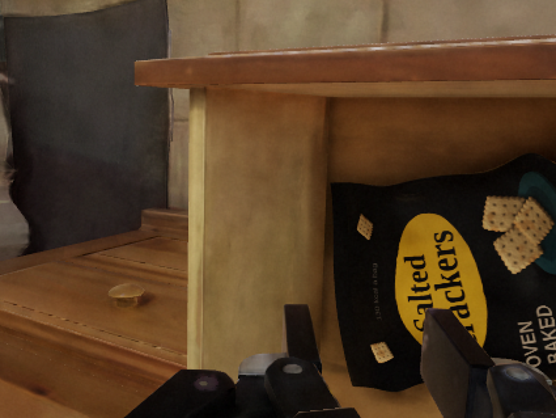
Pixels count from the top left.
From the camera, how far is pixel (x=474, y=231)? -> Around 11.7 inches.
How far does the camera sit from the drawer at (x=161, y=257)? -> Depth: 36.7 inches.
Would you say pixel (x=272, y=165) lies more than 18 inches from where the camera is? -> Nope
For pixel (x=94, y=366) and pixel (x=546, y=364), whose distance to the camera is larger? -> Pixel (x=94, y=366) is further.
